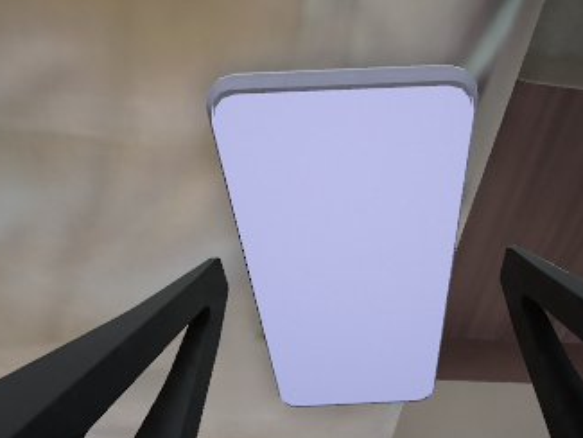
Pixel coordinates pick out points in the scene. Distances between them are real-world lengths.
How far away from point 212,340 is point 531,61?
33.6 centimetres

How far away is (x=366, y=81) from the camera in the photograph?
0.087 m

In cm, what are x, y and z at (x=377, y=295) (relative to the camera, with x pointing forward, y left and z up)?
(12.9, -3.2, -2.7)

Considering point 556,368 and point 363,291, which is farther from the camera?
point 363,291

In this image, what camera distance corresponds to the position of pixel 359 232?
0.373 ft

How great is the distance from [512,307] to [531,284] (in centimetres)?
1.6

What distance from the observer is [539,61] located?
277 mm

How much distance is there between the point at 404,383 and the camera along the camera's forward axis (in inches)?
6.24

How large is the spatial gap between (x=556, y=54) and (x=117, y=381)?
36.3 cm

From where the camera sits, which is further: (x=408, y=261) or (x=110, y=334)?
(x=408, y=261)

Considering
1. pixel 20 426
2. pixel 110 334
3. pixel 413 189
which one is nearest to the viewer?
pixel 20 426

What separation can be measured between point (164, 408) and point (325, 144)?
3.09 inches

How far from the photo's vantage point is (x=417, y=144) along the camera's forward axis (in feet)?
0.309

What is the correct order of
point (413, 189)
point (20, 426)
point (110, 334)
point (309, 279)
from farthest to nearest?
point (309, 279), point (413, 189), point (110, 334), point (20, 426)

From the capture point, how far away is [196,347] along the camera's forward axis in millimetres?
107

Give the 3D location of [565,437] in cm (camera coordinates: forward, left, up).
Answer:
(7.9, -6.5, -5.2)

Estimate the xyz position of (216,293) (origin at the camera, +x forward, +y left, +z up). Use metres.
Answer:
(0.115, 0.021, -0.022)

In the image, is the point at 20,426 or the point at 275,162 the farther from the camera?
the point at 275,162

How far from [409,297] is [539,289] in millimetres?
49

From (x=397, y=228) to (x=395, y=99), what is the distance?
41mm

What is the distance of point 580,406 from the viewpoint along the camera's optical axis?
80 millimetres

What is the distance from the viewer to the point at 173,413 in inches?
3.91

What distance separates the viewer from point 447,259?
116 mm
